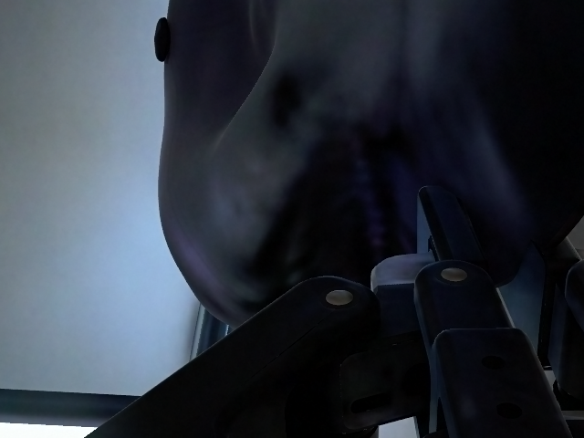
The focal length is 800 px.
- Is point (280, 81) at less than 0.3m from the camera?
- yes
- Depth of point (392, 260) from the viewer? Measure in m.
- 0.141m
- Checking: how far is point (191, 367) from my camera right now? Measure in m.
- 0.104m
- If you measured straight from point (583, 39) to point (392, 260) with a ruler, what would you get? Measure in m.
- 0.050m
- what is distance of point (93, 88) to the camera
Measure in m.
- 0.422m
